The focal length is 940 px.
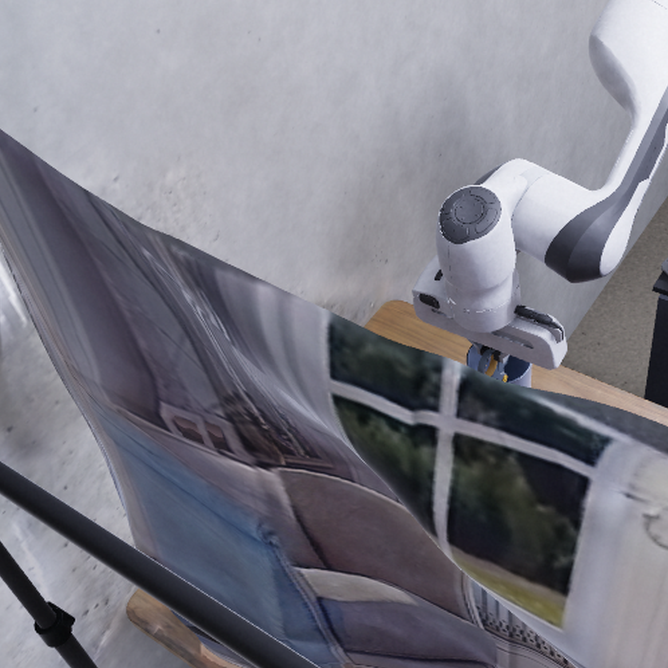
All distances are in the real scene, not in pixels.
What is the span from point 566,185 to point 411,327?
0.698 m

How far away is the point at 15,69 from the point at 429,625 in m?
0.714

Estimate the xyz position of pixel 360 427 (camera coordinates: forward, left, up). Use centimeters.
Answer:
(60.3, -1.7, -6.0)

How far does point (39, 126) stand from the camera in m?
1.027

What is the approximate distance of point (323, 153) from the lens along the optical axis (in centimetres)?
146.9

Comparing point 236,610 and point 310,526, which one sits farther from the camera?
point 236,610

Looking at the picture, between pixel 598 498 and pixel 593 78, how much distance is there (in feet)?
6.254

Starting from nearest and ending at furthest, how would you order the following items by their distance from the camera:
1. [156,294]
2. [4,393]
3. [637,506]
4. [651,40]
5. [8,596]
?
[637,506]
[156,294]
[651,40]
[4,393]
[8,596]

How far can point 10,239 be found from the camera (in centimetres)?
81.3

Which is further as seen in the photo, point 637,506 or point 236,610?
point 236,610

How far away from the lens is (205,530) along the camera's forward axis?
1003 mm

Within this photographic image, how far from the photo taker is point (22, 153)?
0.667m

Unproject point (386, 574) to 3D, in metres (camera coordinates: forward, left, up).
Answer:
(0.915, -0.051, -0.234)

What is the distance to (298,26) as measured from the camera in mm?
1316

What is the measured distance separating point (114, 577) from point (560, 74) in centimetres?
142.4

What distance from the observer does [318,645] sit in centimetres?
104.4

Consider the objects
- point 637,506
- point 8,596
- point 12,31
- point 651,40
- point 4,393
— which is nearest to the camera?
point 637,506

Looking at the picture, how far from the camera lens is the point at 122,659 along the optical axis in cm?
149.5

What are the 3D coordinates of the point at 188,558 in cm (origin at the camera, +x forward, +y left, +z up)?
(108.7, 16.8, -25.9)

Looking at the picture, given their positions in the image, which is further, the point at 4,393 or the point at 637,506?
the point at 4,393

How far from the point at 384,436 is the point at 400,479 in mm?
35

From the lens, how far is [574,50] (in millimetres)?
2105

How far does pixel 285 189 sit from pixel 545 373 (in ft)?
1.813
